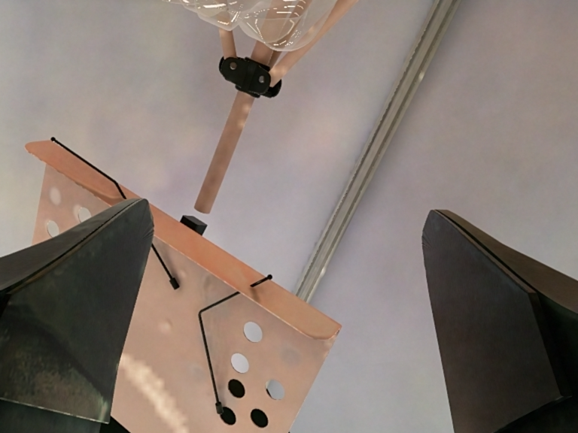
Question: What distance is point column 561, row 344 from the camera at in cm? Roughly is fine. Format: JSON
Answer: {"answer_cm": 8}

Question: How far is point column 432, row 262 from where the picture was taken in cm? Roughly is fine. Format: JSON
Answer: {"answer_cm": 14}

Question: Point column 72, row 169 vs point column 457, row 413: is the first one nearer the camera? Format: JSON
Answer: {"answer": false}

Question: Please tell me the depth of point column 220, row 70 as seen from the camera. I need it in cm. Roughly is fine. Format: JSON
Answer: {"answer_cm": 46}

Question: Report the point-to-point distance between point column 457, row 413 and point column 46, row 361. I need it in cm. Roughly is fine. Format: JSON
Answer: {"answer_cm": 10}

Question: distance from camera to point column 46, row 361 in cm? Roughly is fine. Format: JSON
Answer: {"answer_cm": 9}

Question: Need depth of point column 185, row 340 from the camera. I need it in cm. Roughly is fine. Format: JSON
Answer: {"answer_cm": 52}

